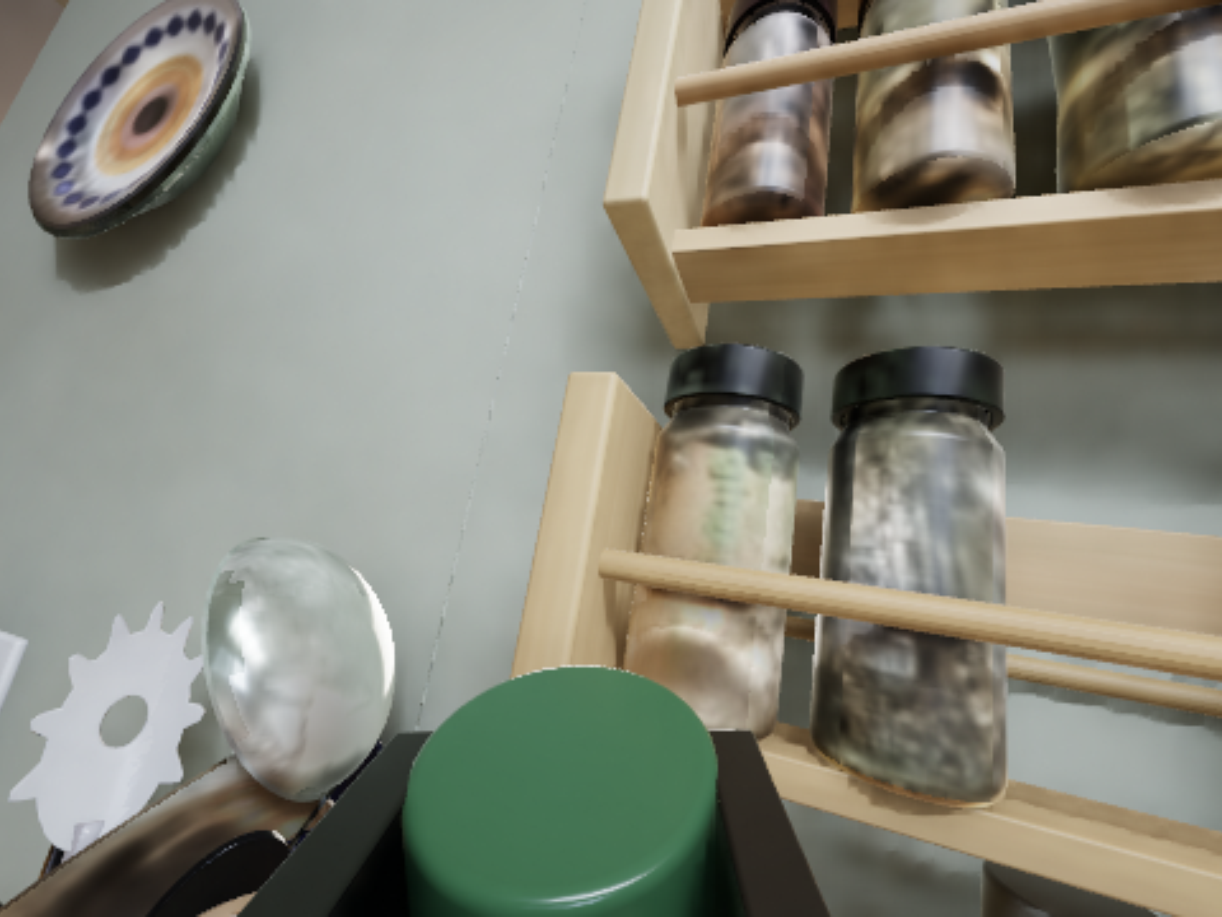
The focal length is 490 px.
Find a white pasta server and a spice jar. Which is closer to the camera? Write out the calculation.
White pasta server: pixel (148, 661), depth ≈ 23.4 cm
Spice jar: pixel (1157, 120), depth ≈ 12.5 cm
Comparison: 12.5 < 23.4
Closer to the camera: spice jar
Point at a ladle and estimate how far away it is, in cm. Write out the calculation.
Pixel: (306, 694)
Edge pixels: (231, 549), (358, 765)
Span in pixels = √((358 − 231)² + (765 − 549)²) = 251 px
Physical span ≈ 8.7 cm
Depth = focal length × physical span ÷ span in pixels = 490 × 8.7 ÷ 251 = 17.0 cm
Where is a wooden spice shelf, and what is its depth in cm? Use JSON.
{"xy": [879, 245], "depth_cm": 15.6}
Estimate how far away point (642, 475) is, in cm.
15.6
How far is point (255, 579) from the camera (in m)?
0.162
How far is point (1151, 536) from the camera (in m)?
0.160
